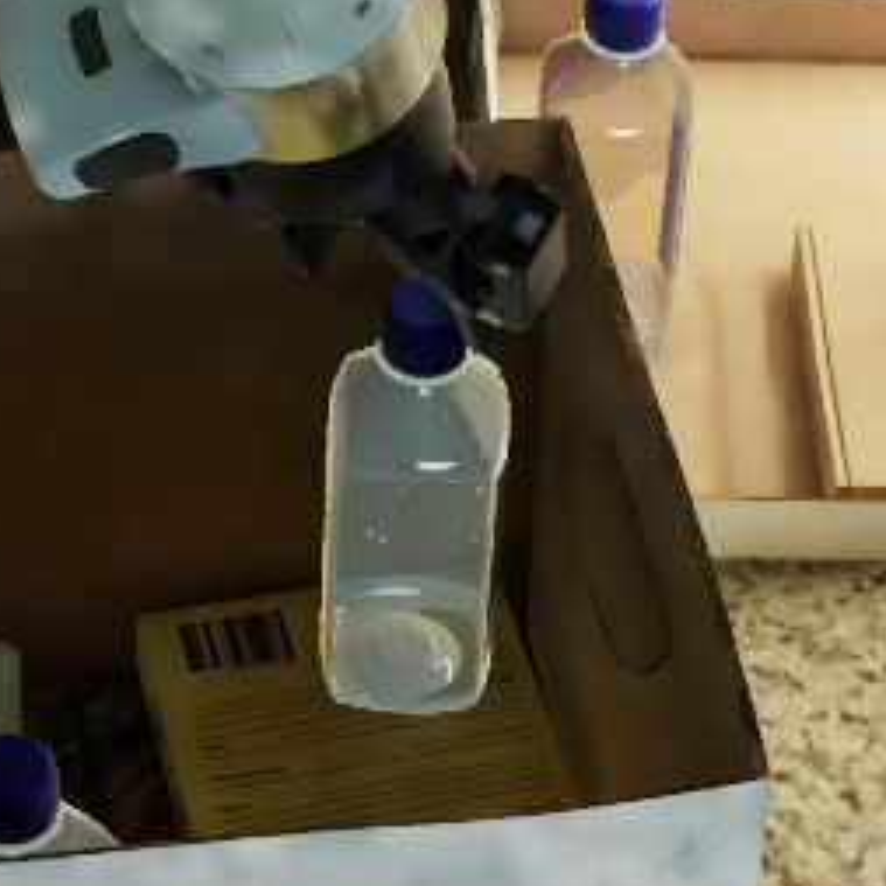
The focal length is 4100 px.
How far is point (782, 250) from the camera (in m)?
1.773
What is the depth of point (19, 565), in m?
1.515
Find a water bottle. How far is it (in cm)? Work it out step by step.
Location: (404, 586)
Opposite edges: (326, 524), (500, 535)
Apparent size = √((500 - 326)² + (535 - 524)²) = 174 px
Actual size ≈ 6.1 cm
Distance from the camera = focal length × actual size / apparent size = 4100 × 6.1 / 174 = 143.7 cm
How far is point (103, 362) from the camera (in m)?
1.452
